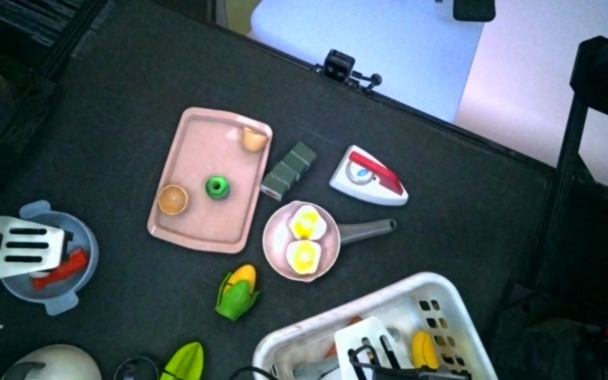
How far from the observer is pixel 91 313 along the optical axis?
0.575m

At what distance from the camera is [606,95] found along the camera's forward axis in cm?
72.3

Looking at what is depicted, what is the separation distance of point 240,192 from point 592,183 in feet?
1.989

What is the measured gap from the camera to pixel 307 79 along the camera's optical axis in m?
0.705

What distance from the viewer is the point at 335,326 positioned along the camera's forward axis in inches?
23.34

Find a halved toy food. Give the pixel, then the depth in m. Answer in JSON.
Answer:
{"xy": [310, 252], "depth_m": 0.599}

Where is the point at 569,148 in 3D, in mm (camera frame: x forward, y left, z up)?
(698, -457, 72)

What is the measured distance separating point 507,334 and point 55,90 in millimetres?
774

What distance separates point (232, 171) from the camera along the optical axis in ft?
2.117

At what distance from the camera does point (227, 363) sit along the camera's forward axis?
0.574 metres

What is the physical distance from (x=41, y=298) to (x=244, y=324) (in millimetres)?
270

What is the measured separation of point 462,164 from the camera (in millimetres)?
691

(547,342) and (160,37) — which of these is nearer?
(547,342)

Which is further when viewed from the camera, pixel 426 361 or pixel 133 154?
pixel 133 154

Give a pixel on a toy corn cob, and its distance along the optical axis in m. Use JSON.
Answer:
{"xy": [233, 299], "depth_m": 0.556}

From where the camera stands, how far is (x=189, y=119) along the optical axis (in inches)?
25.89

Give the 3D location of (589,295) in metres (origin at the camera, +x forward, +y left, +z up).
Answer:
(0.653, -0.461, -0.171)

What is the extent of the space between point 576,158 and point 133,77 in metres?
0.763

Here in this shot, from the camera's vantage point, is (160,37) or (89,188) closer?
(89,188)
